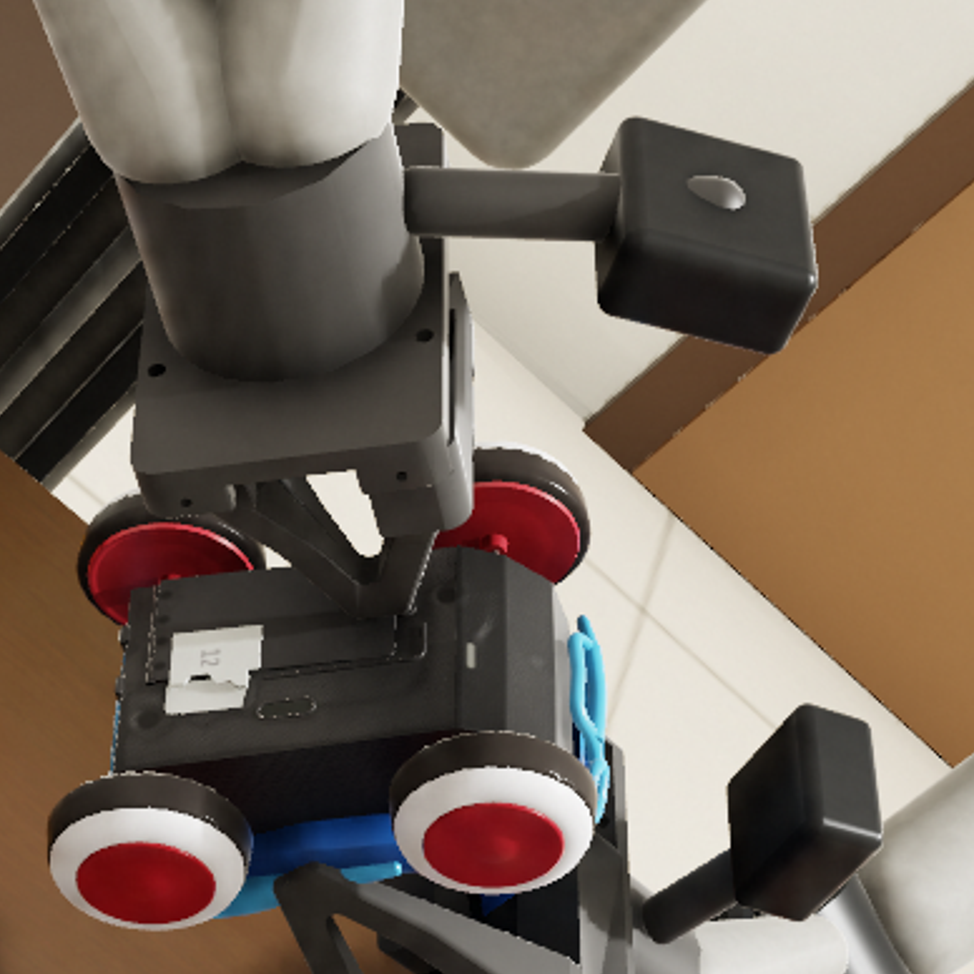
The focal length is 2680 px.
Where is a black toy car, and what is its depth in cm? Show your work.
Location: (217, 636)
Opposite edges: (115, 695), (604, 673)
Apparent span = √((604 − 115)² + (695 − 673)²) = 489 px
Real span ≈ 12.0 cm
Distance = focal length × real span / apparent span = 2680 × 12.0 / 489 = 65.8 cm
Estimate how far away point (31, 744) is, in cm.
88.9
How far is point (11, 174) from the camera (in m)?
1.64
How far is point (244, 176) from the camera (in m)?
0.52
